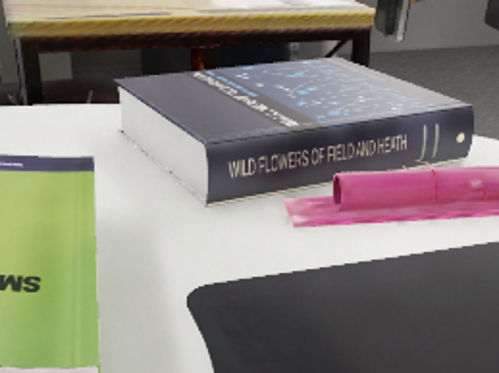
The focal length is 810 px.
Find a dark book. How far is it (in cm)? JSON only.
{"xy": [278, 149], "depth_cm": 58.3}
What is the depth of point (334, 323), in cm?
43.0
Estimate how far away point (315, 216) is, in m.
0.555
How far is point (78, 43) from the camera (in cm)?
126.3
